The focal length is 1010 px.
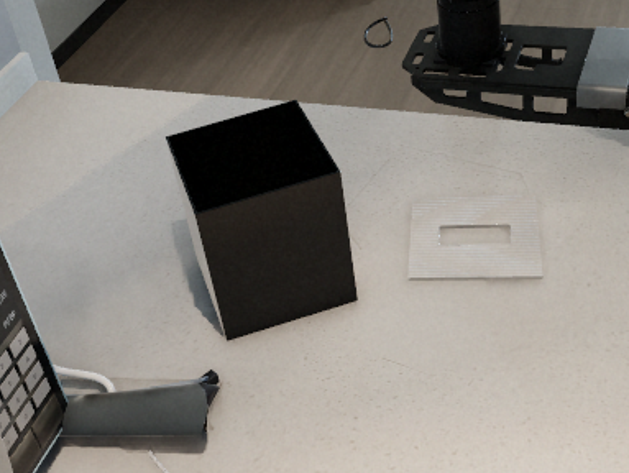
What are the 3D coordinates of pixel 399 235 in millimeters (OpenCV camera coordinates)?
(85, -1, 1016)

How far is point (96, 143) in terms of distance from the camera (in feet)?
4.003

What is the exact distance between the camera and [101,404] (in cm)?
82.2

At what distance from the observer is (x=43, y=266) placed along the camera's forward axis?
1048mm

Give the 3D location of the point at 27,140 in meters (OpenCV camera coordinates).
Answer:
(-0.363, -0.121, 1.247)

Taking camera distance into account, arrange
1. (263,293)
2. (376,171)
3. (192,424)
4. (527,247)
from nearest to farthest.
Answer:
1. (192,424)
2. (263,293)
3. (527,247)
4. (376,171)

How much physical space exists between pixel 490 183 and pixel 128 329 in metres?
0.403

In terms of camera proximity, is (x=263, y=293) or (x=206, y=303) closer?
(x=263, y=293)

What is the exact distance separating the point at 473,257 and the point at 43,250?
45.5cm

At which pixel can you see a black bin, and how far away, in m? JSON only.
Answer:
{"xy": [299, 242], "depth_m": 0.885}

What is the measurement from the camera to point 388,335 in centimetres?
91.1

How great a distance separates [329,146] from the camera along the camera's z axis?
115.1 centimetres

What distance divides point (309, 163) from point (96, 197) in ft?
0.964

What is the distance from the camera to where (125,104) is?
4.212 ft

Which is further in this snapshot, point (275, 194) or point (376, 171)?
point (376, 171)

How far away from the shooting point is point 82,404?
2.720 ft

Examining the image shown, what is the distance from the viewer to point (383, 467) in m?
0.801

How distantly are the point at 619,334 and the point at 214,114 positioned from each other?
1.888 feet

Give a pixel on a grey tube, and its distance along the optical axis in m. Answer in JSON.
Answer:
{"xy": [86, 411], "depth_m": 0.825}
